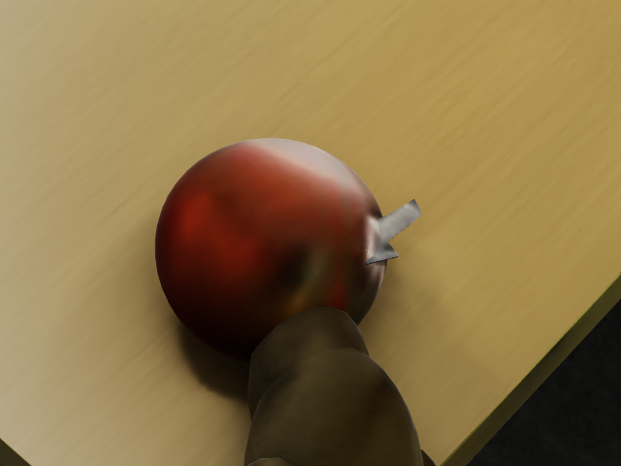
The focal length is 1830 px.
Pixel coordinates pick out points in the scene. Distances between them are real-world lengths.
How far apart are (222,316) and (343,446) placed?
3.23 inches

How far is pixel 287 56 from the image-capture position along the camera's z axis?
86.7 centimetres

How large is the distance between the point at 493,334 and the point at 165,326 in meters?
0.14

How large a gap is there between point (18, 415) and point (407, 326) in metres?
0.17

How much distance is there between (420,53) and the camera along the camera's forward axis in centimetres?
87.0

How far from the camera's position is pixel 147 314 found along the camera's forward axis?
78.8 cm

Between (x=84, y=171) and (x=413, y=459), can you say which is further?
(x=84, y=171)

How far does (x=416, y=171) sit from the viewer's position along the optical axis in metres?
0.83

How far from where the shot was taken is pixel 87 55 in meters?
0.86

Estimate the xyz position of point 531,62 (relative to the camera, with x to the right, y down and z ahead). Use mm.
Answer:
(105, -81, 868)

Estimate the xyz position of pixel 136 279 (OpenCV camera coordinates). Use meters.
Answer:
(-0.076, 0.020, 0.798)

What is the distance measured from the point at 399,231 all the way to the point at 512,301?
6.2cm

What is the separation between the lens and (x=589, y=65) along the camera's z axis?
2.849 feet

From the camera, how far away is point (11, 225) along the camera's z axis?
0.81 m

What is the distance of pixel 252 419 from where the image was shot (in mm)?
718

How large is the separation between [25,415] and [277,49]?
0.22 metres

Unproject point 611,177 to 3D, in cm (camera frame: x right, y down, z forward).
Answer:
(13.7, -2.5, 83.3)

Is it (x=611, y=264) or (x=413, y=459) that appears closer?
(x=413, y=459)

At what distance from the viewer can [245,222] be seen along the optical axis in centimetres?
73.8

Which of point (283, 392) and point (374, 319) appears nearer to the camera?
point (283, 392)

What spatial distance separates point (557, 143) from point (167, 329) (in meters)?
0.20

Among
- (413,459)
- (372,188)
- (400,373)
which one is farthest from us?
(372,188)

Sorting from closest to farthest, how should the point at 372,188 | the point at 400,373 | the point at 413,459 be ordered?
the point at 413,459 → the point at 400,373 → the point at 372,188
